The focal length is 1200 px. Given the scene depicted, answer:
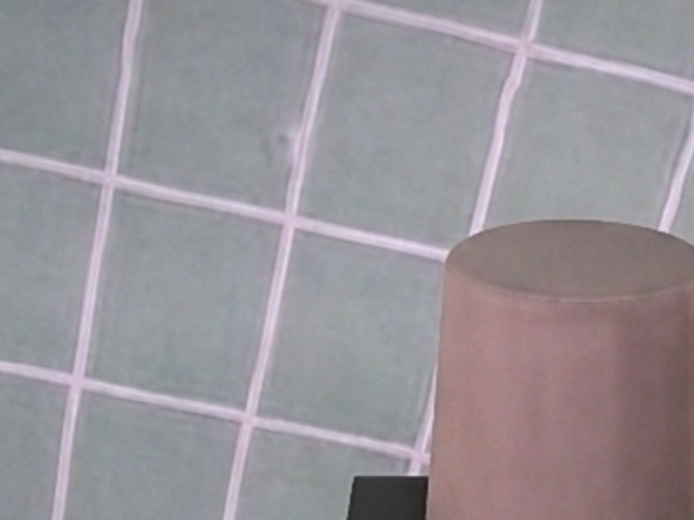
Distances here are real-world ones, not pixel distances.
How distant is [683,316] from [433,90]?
18.7 centimetres

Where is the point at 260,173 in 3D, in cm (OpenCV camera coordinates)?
(-1.8, -1.8, 25.6)

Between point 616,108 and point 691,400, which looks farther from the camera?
point 616,108

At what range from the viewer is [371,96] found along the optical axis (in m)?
0.25

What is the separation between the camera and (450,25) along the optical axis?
0.791 feet

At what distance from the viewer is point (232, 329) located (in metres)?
0.27

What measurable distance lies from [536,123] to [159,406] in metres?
0.10

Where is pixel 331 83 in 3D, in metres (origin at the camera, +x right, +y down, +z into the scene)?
(-0.003, -0.036, 0.247)

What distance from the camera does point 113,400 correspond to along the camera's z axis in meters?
0.27

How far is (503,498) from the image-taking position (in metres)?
0.07

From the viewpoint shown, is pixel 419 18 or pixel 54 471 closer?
pixel 419 18

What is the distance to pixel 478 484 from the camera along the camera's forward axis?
6.7 centimetres

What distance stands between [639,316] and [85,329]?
221 millimetres

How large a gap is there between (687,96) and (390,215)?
0.07m

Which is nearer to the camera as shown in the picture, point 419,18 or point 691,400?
point 691,400

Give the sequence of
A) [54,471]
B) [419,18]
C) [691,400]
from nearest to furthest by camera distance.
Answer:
[691,400] → [419,18] → [54,471]

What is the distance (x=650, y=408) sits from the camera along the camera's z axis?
63 mm

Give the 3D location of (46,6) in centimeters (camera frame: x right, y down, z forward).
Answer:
(-6.0, -5.1, 24.7)

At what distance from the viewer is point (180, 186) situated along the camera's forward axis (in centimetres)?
25.8

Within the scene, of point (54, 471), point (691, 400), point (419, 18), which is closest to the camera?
point (691, 400)

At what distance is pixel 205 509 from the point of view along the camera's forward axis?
0.925 feet

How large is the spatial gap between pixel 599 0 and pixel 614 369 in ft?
0.62
